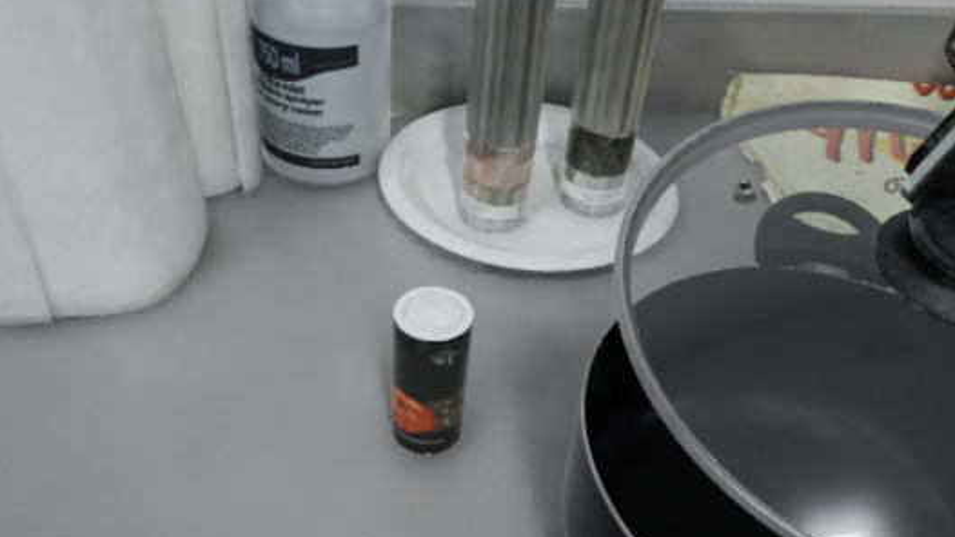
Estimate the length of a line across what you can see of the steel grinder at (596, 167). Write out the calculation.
Real span ≈ 5.0 cm
Edge pixels: (563, 161), (628, 174)
Span in pixels = √((628 − 563)² + (174 − 161)²) = 66 px
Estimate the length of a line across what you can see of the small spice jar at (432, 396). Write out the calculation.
Real span ≈ 3.9 cm
Edge pixels: (392, 393), (464, 400)
Span in pixels = √((464 − 392)² + (400 − 393)²) = 72 px
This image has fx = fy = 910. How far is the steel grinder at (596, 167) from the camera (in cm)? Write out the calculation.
Distance from the camera = focal length × real span ÷ span in pixels = 910 × 5.0 ÷ 66 = 68.9 cm
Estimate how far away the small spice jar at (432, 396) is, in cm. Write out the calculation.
Distance from the camera = focal length × real span ÷ span in pixels = 910 × 3.9 ÷ 72 = 49.3 cm
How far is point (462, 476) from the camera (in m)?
0.502
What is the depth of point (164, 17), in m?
0.565
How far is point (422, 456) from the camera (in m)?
0.509
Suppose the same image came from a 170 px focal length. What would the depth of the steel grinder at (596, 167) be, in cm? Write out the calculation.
Distance from the camera = focal length × real span ÷ span in pixels = 170 × 5.0 ÷ 66 = 12.9 cm
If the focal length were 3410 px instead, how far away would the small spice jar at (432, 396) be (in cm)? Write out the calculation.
Distance from the camera = focal length × real span ÷ span in pixels = 3410 × 3.9 ÷ 72 = 184.7 cm
